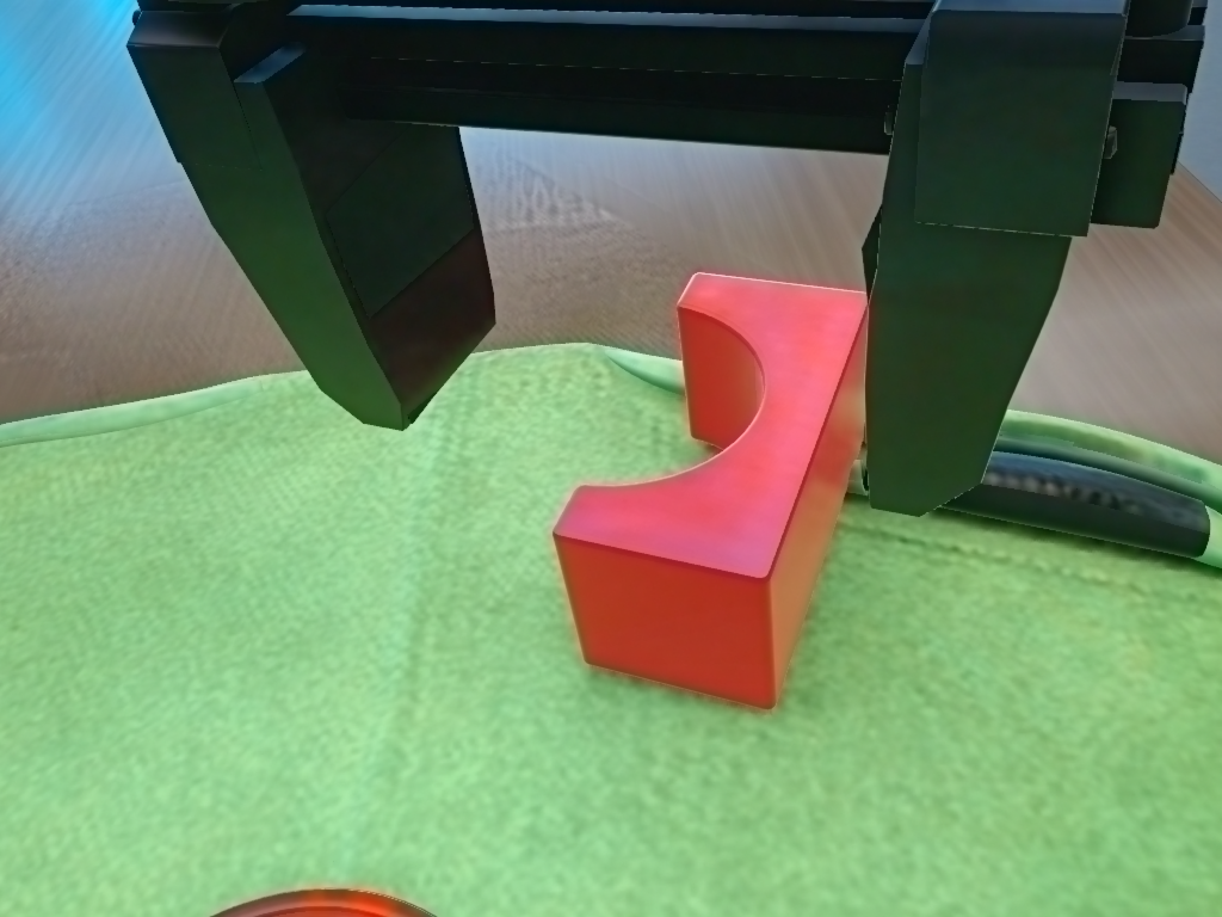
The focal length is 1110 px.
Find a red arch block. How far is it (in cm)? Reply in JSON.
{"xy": [757, 385], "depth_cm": 16.5}
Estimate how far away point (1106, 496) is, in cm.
16.2
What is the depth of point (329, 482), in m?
0.20
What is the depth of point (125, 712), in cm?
16.4
